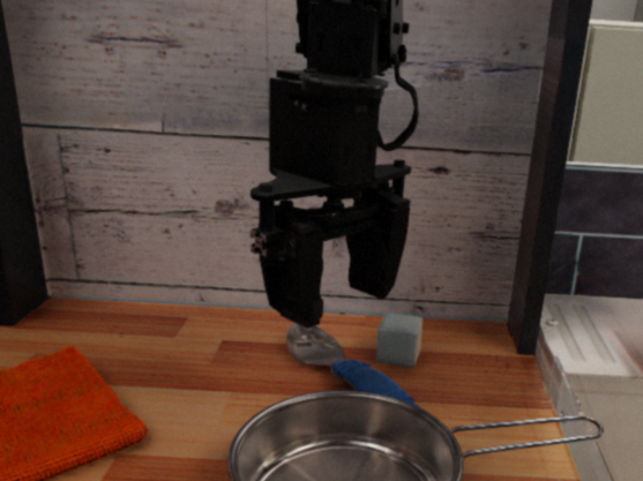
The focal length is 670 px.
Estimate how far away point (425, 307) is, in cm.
47.6
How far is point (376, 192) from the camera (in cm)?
34.6
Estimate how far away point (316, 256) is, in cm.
30.4
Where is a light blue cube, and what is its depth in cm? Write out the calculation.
Pixel: (399, 351)
Endpoints: (395, 365), (402, 315)
Apparent size = √((402 − 395)² + (365 − 315)²) = 50 px
Actual size ≈ 3.2 cm
Distance = focal length × actual size ÷ apparent size = 670 × 3.2 ÷ 50 = 42.9 cm
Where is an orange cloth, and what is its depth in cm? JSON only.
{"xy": [36, 403], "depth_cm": 34.5}
